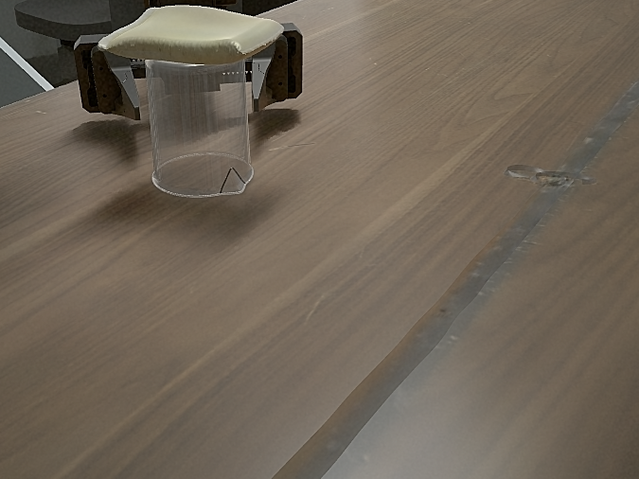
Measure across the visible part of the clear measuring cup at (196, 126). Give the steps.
Physical size: about 6.8 cm
Opposite edges: (150, 130), (247, 123)
Size in the image = sqrt((247 - 150)^2 + (130 - 123)^2) = 97 px
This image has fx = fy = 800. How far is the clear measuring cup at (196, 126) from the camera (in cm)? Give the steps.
Distance = focal length * physical size / size in the image = 800 * 6.8 / 97 = 56.1 cm
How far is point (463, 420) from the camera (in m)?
0.358
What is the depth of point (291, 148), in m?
0.632
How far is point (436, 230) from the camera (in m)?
0.510
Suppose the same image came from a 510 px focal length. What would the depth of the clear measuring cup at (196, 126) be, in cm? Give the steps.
Distance = focal length * physical size / size in the image = 510 * 6.8 / 97 = 35.8 cm
